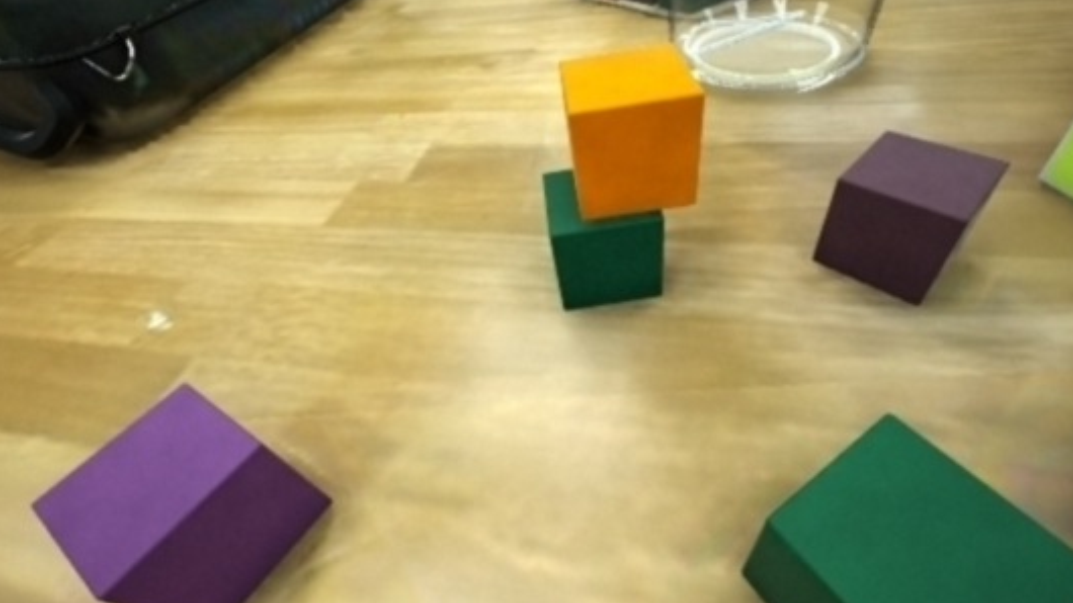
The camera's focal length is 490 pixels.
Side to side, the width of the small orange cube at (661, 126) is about 2.6 cm.
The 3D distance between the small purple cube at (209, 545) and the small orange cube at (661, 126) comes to 10.4 cm.
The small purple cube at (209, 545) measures 3.5 cm across.
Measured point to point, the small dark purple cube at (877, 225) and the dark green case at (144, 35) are 30.4 cm apart.
